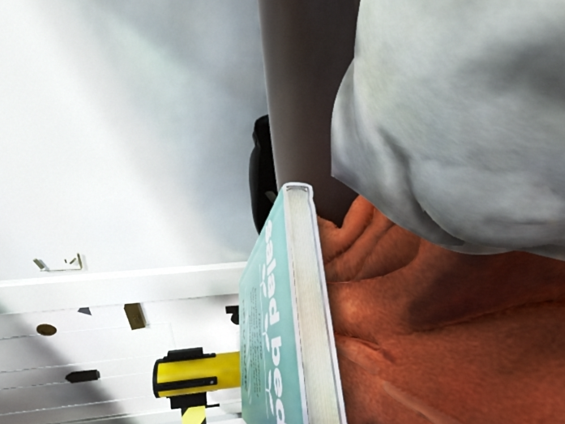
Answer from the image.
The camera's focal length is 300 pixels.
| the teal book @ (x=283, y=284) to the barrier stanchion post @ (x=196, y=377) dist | 431 mm |
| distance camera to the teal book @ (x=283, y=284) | 176 mm |
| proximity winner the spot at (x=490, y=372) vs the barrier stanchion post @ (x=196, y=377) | the spot at (x=490, y=372) |
